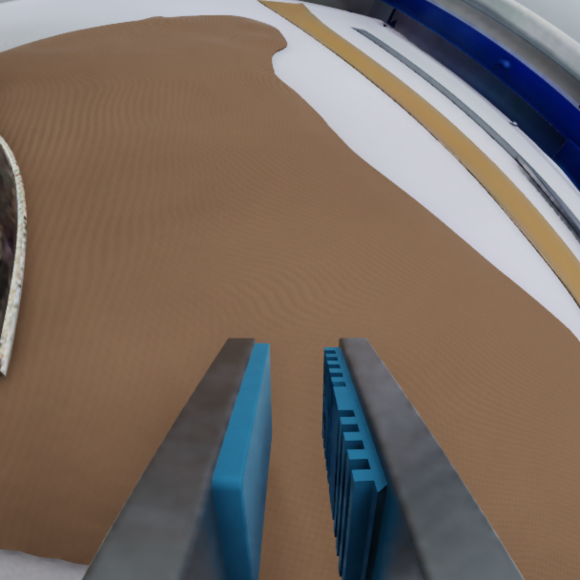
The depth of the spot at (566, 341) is 0.208 meters.
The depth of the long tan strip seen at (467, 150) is 0.341 meters.
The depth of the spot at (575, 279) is 0.265 meters.
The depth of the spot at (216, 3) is 0.476 meters.
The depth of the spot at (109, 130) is 0.204 meters.
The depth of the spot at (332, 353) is 0.077 meters.
